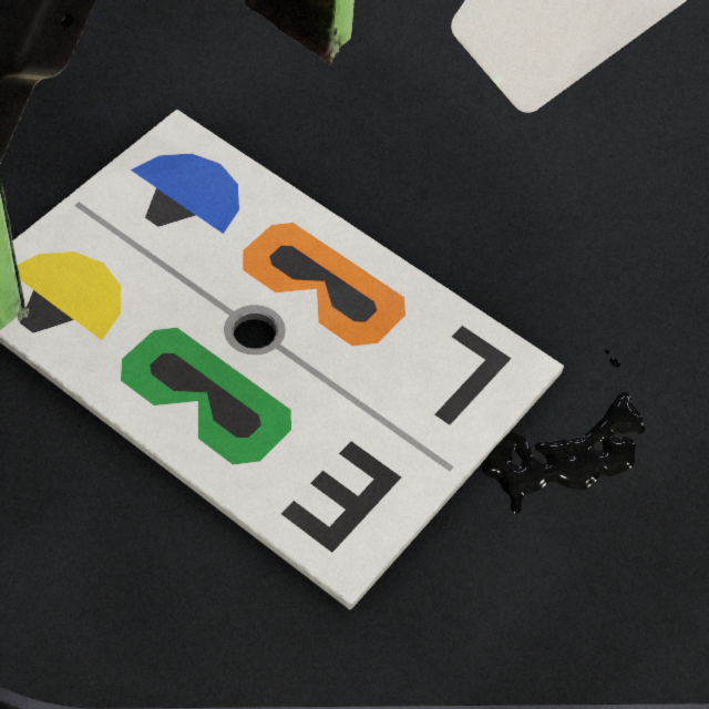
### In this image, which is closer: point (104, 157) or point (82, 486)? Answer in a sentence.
Point (82, 486) is the nearer one.

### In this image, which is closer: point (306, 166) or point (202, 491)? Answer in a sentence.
Point (202, 491) is the nearer one.

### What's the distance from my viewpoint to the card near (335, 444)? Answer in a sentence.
It's roughly 30.5 cm from the lens.

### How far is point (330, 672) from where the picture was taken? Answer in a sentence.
It's 28.1 cm away.

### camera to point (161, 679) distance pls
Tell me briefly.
About 27.9 cm.

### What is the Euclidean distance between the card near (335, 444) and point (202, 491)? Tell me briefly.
Roughly 2.8 cm in a straight line.

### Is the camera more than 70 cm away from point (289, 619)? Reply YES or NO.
NO

